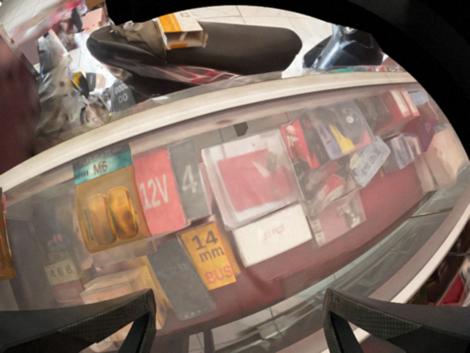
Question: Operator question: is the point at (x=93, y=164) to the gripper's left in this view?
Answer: yes

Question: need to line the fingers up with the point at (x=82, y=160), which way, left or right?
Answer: My answer: left.

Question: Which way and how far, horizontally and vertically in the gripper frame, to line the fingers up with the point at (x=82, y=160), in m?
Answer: Move 0.161m to the left and 0.066m up.

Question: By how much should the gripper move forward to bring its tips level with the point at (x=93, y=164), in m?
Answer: Around 0.106m forward.

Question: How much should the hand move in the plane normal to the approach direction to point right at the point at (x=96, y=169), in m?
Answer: Shift 0.141m to the left and 0.056m up.

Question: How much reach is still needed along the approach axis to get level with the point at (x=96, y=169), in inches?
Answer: Something like 4.1in.

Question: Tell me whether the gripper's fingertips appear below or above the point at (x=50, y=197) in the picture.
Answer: In the picture, the gripper's fingertips are below the point at (x=50, y=197).

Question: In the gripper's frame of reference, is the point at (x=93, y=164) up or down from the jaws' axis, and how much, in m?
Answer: It's 0.061m up in the gripper's frame.

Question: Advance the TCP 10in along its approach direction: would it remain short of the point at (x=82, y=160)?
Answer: no

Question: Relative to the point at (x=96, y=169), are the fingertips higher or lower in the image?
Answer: The fingertips are lower in the image.

